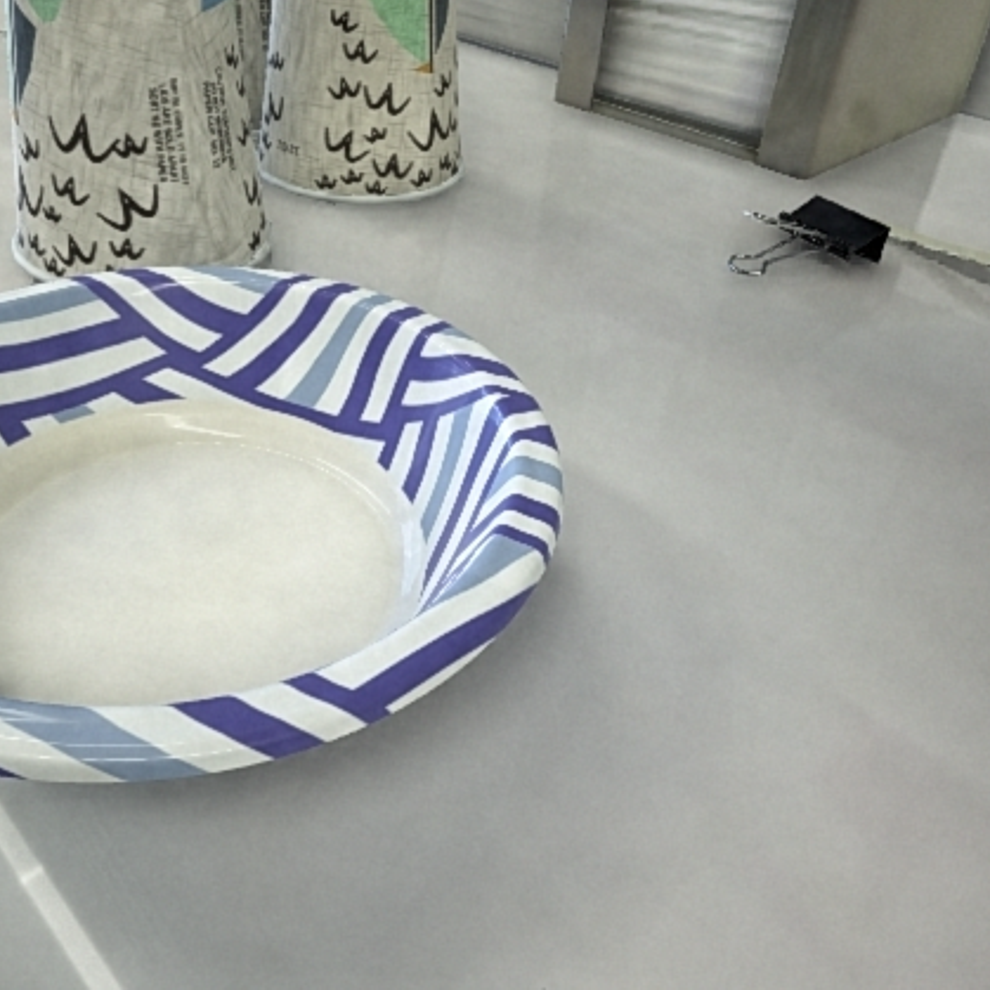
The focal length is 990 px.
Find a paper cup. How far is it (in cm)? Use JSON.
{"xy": [346, 64], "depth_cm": 35.9}
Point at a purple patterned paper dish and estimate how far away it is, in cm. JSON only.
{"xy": [10, 499], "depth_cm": 22.5}
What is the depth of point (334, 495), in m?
0.23
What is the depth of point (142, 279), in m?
0.24
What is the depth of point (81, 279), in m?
0.24
